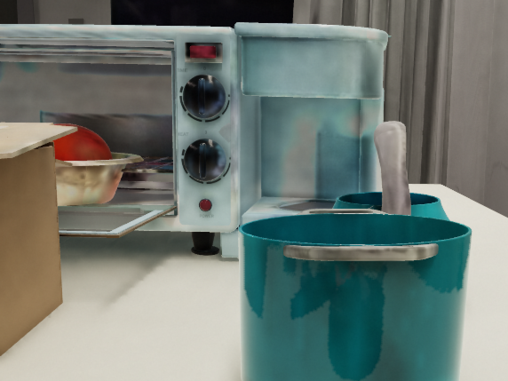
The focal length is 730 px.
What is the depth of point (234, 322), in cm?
47.9
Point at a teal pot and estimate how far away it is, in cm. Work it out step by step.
Position in the image: (381, 293)
Opposite edges: (239, 313), (466, 309)
Span in pixels = √((466 - 239)² + (313 - 309)²) = 227 px
Physical span ≈ 10.5 cm
Depth = focal length × physical span / span in pixels = 730 × 10.5 / 227 = 33.8 cm
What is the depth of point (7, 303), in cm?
41.4
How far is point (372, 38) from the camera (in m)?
0.641
